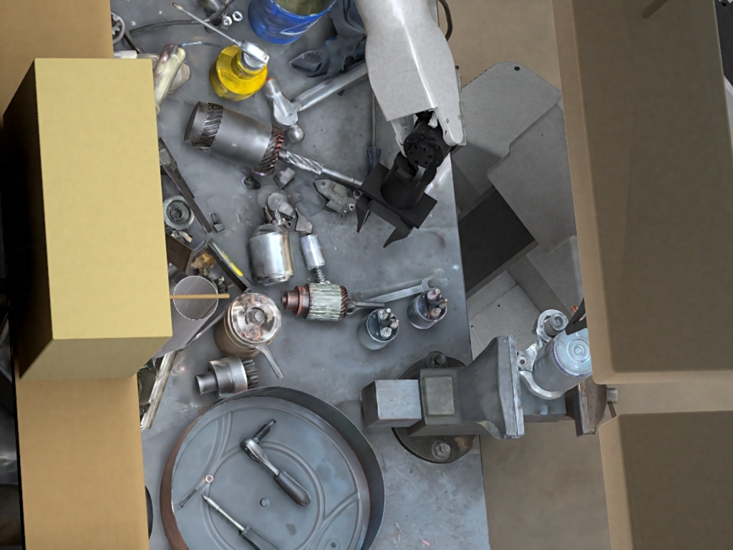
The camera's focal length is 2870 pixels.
Tell me the distance between the silver metal cylinder near (268, 251) and the large gray armature near (245, 145). In m, please.
Answer:
0.16
How far do you reckon the steel ratchet near (261, 459) is from the upright solenoid near (371, 336)? In m, please.
Answer:
0.25
Could you estimate how far the upright solenoid near (371, 336) is from the camera? In m, please.
Answer:
4.21
Which is the closer of the two, the silver metal cylinder near (268, 251) or the spot at pixel (89, 475)?
Answer:
spot at pixel (89, 475)
How far is the grey bench vise near (492, 389) from where the picture was taken? In m, please.
Answer:
4.13
How far into the scene is the large gray armature near (245, 145), counting from the camera? In m, please.
Answer:
4.21
